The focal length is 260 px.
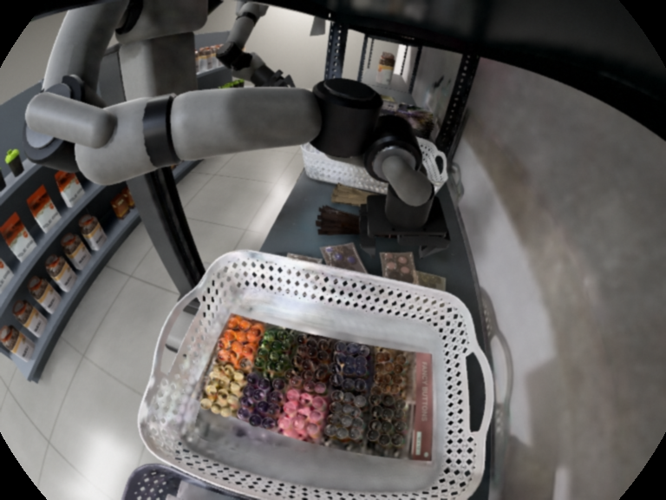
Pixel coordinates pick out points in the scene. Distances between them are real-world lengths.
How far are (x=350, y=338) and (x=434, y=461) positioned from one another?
19.5 centimetres

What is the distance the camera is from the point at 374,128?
0.217 meters

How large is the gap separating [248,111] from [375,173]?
0.131m

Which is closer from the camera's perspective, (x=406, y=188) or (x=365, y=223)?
(x=406, y=188)

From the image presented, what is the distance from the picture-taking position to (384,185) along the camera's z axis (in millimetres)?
543

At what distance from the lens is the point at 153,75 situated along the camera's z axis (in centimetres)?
32.9

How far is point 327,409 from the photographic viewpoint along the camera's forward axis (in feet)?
0.846

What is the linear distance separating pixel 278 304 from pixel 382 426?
20.7 centimetres

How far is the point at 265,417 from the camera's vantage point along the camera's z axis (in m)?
0.237

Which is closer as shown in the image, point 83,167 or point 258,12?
point 83,167

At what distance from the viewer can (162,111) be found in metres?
0.148

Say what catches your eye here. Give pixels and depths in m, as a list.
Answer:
- white basket (246, 446): 0.215 m
- multicoloured pack (380, 413): 0.252 m

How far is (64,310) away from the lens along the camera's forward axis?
3.063 feet

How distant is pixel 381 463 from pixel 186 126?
0.371 metres

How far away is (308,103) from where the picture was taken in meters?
0.188

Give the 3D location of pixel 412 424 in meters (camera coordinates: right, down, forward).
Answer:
(0.093, 0.204, 0.249)

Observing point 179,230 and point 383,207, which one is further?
point 179,230

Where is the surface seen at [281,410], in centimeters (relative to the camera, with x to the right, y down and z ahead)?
(-5.8, 17.8, 25.0)
